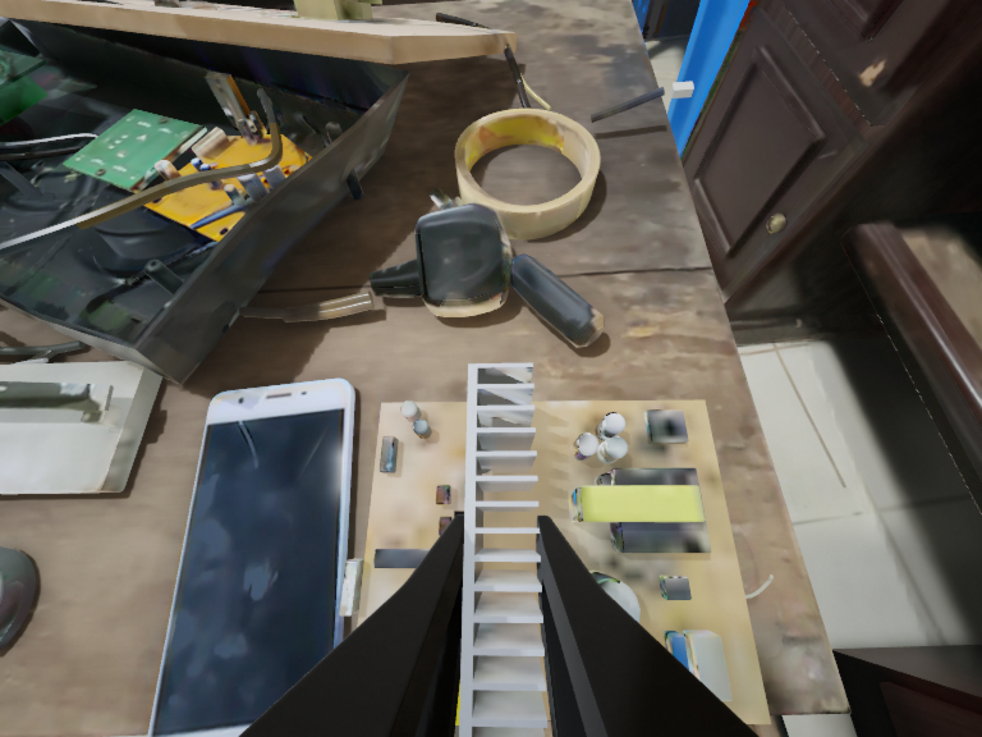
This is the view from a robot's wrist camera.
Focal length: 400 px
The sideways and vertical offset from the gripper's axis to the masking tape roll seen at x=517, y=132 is 0.8 cm to the right and 12.5 cm up.
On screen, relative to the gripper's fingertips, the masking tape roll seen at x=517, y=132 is higher.
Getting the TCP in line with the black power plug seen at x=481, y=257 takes 1.1 cm to the left and 5.6 cm up.
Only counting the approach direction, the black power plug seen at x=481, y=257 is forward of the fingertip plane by 12.8 cm.
